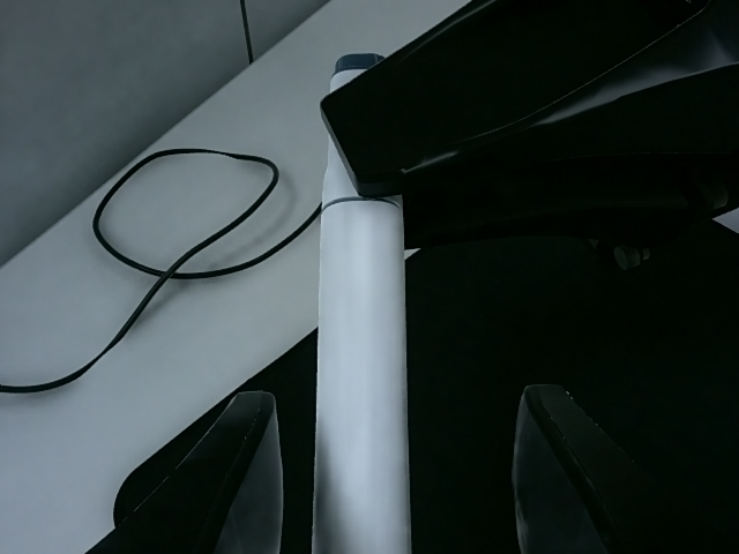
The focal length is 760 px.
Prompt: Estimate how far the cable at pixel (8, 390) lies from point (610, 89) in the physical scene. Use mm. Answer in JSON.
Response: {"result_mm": 251}

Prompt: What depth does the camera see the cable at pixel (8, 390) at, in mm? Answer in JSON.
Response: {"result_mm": 289}

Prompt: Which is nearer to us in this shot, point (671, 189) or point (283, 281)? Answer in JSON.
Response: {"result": "point (671, 189)"}

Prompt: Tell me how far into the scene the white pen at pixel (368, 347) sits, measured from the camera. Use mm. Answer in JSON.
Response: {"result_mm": 128}

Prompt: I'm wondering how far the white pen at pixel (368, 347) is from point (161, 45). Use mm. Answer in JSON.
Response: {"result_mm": 308}

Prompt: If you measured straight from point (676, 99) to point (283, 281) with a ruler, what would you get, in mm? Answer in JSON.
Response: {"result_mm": 230}

